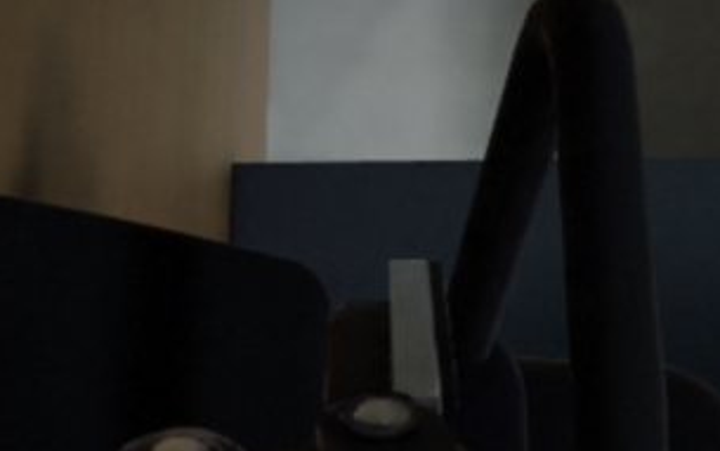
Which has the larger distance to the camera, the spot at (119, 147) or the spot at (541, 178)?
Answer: the spot at (119, 147)
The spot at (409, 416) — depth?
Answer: about 12.1 cm
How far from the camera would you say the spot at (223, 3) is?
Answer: about 60.6 cm
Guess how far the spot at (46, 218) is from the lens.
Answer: about 25.4 cm
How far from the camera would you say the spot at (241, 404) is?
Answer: about 25.8 cm
